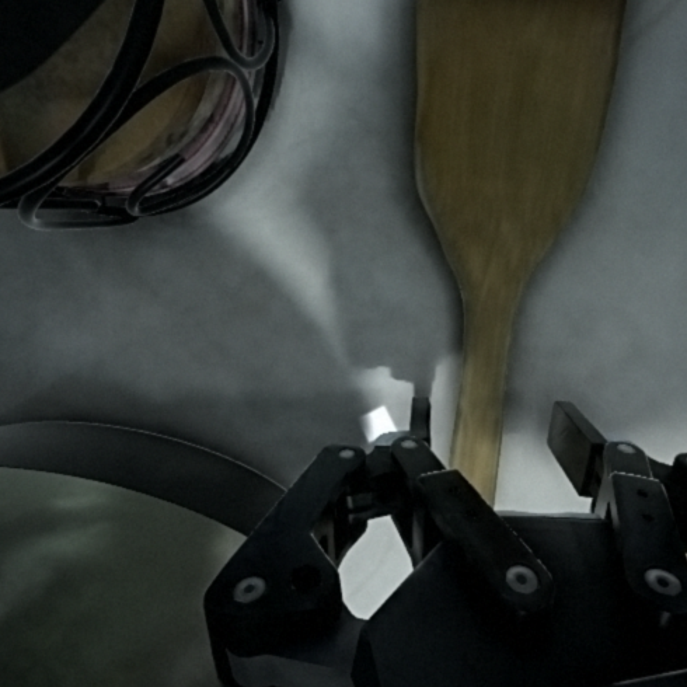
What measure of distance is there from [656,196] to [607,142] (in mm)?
28

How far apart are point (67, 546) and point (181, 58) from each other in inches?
5.17

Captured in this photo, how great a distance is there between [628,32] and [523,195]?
5.9 cm

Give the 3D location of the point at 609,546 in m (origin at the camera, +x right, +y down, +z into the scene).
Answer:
(0.059, 0.045, 0.071)

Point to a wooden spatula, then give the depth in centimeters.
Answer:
[520,49], 12.3 centimeters

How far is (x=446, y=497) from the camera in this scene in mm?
83

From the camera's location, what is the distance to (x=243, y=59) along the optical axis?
0.350ft

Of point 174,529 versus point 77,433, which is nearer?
point 174,529

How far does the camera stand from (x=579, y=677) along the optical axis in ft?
0.159

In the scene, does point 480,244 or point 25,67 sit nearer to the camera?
point 25,67

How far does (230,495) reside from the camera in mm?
166

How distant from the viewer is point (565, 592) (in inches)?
2.45

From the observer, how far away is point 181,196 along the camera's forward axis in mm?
146

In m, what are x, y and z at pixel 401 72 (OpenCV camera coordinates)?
(0.024, -0.087, 0.140)

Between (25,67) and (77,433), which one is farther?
(77,433)

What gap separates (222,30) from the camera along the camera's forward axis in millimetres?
96

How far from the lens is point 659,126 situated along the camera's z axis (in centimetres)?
12.8

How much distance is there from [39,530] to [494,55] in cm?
19.4
